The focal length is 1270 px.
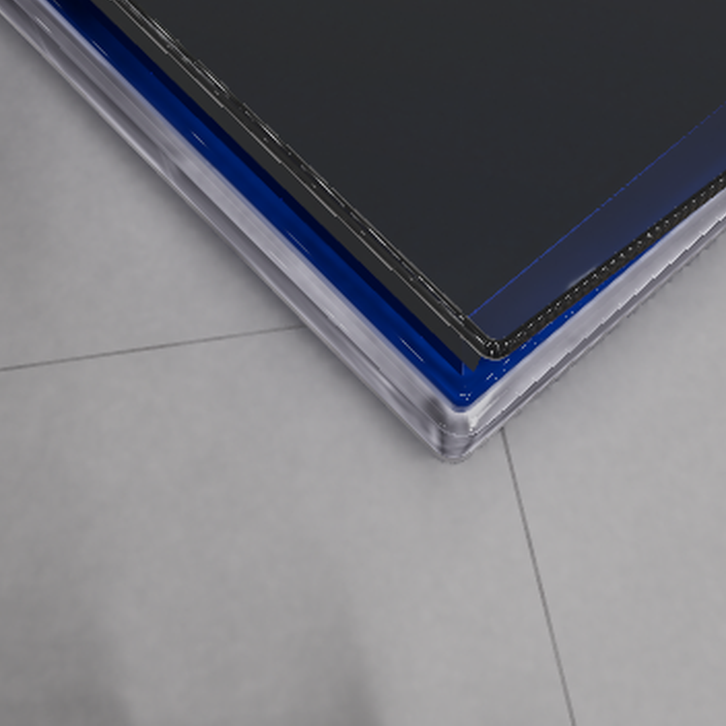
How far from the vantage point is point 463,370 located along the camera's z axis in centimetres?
14.6

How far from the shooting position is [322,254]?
15.2 cm

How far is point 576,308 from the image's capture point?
14.9cm

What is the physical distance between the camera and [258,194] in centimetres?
15.5

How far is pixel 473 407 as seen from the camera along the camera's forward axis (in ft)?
0.480

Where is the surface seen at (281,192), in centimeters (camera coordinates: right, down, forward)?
(-1.0, -2.1, 15.6)

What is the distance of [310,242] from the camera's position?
0.500 feet

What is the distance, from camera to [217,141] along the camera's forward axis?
6.23 inches

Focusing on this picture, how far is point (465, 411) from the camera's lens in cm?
14.6

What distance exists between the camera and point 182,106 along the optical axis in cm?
16.0
